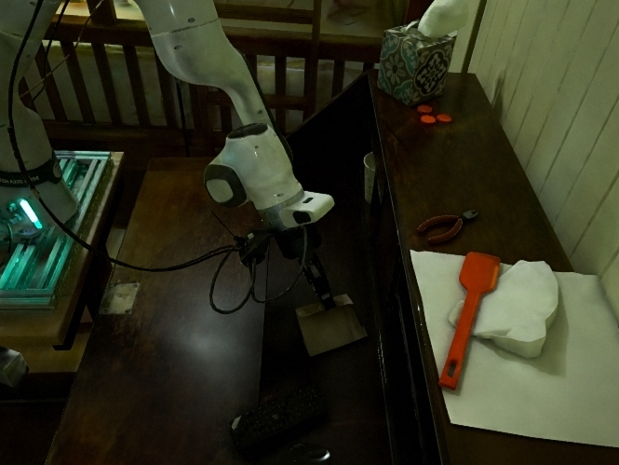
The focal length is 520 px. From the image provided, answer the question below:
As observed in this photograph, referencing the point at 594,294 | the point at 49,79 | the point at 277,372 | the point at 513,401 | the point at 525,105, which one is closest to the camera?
the point at 513,401

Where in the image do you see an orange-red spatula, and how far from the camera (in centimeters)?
(481,275), 77.9 centimeters

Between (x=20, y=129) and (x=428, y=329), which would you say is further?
(x=20, y=129)

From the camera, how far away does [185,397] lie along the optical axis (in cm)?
91.9

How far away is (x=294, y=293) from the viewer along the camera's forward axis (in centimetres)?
109.1

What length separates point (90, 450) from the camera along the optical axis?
85.4cm

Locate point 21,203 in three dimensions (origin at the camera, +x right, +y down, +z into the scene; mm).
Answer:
(-573, -57, 1078)

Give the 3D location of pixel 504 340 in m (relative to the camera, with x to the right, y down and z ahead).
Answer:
(0.265, 0.146, 0.687)

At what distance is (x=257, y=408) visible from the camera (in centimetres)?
89.9

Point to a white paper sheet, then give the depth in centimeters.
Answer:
(606, 398), 64.2 centimeters

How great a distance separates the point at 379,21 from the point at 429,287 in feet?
5.410

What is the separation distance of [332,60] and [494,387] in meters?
1.378

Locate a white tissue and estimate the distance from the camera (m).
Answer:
(519, 321), 0.696 m

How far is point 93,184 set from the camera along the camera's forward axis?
1291 millimetres

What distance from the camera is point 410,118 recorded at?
1.127m

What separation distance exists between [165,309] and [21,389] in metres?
1.007

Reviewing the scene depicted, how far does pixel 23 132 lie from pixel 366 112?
774 mm

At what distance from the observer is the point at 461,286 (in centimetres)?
77.5

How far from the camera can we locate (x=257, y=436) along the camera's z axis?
834mm

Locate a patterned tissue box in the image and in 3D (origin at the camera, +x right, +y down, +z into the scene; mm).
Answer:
(413, 73), at (224, -338, 1109)

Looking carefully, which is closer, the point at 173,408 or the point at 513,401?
the point at 513,401
